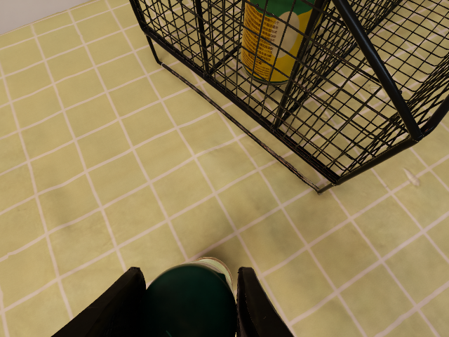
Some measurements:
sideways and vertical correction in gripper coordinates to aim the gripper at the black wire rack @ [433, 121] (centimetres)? Shift 10.4 centimetres to the right and 6.5 centimetres up.
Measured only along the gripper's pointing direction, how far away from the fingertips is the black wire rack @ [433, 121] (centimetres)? It's 2.3 centimetres.
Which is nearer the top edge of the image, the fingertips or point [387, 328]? The fingertips are closer to the top edge than point [387, 328].
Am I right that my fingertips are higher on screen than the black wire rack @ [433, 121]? No.
